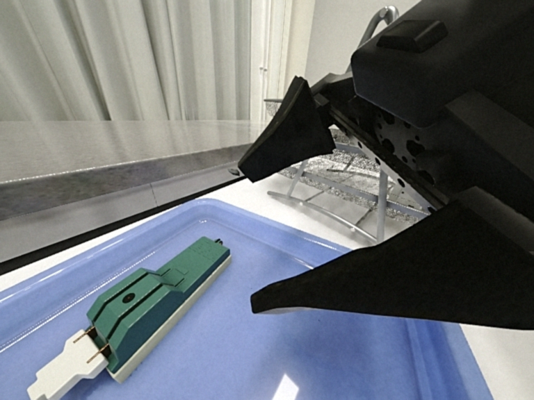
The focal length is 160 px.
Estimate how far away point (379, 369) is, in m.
0.125
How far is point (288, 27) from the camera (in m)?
1.219
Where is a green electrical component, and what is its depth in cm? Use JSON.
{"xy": [118, 328], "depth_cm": 10.5}
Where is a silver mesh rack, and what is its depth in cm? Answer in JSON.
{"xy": [378, 199], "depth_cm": 21.3}
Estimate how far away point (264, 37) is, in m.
1.074
